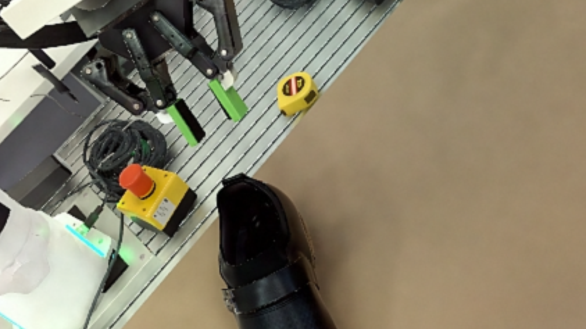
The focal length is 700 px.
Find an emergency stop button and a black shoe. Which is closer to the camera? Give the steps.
Emergency stop button: pixel (140, 203), depth: about 98.7 cm
Black shoe: pixel (249, 243), depth: about 68.1 cm
Comparison: 68.1 < 98.7
Answer: black shoe
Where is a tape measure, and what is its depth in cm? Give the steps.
Pixel: (292, 92)
Edges: (278, 101), (314, 83)
Size in the image = sqrt((314 - 278)^2 + (101 - 83)^2) = 40 px
True size: about 6.0 cm
Depth = focal length * true size / size in the image = 700 * 6.0 / 40 = 105.0 cm
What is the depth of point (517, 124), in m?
0.66
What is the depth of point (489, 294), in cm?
56.4
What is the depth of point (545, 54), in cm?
69.1
